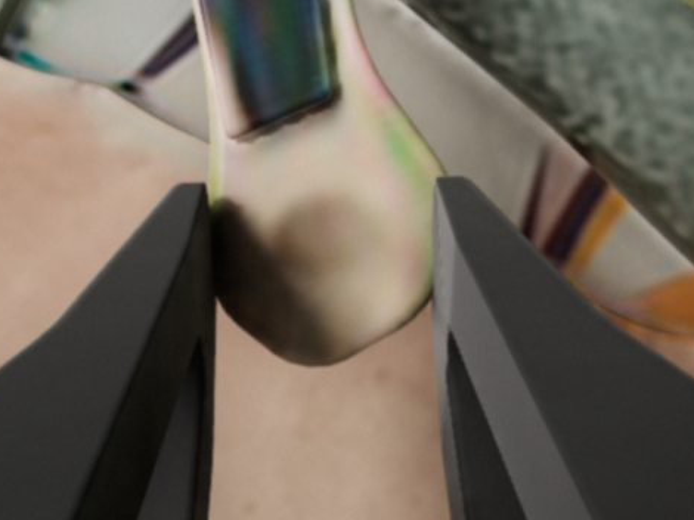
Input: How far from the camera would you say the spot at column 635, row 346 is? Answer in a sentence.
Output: The image puts the spot at column 635, row 346 at a depth of 8.0 centimeters.
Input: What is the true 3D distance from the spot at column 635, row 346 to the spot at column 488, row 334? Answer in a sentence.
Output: The distance from the spot at column 635, row 346 to the spot at column 488, row 334 is 1.2 centimeters.
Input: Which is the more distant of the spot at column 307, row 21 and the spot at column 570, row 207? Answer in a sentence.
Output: When the spot at column 307, row 21 and the spot at column 570, row 207 are compared by camera distance, the farther is the spot at column 570, row 207.
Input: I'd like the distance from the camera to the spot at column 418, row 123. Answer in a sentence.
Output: The spot at column 418, row 123 is at a depth of 16.7 centimeters.
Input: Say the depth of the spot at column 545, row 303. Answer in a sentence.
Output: The spot at column 545, row 303 appears at a camera distance of 8.7 centimeters.
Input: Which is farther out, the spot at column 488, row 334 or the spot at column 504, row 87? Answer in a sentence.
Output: Of the spot at column 488, row 334 and the spot at column 504, row 87, the one farther from the camera is the spot at column 504, row 87.
